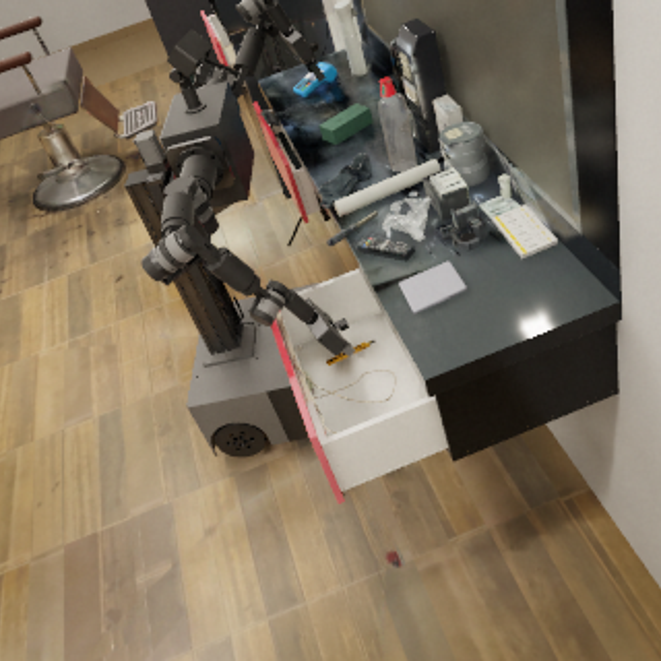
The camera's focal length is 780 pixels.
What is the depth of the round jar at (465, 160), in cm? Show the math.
Physical size ≈ 11.7 cm
Edges: (444, 165), (487, 155)
Size in the image = √((487 − 444)² + (165 − 155)²) = 44 px
Depth = focal length × physical size / size in the image = 780 × 11.7 / 44 = 207.4 cm
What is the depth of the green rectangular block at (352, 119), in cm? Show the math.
Physical size ≈ 17.6 cm
Edges: (322, 138), (369, 110)
Size in the image = √((369 − 322)² + (138 − 110)²) = 55 px
Depth = focal length × physical size / size in the image = 780 × 17.6 / 55 = 249.6 cm
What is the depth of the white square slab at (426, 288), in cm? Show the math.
Physical size ≈ 13.5 cm
Edges: (407, 298), (458, 274)
Size in the image = √((458 − 407)² + (298 − 274)²) = 56 px
Depth = focal length × physical size / size in the image = 780 × 13.5 / 56 = 188.0 cm
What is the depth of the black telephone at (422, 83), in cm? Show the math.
Physical size ≈ 36.9 cm
Edges: (411, 21), (435, 152)
Size in the image = √((435 − 411)² + (152 − 21)²) = 133 px
Depth = focal length × physical size / size in the image = 780 × 36.9 / 133 = 216.4 cm
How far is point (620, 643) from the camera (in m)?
2.057
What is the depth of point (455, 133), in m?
2.079
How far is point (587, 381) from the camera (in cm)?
181.9
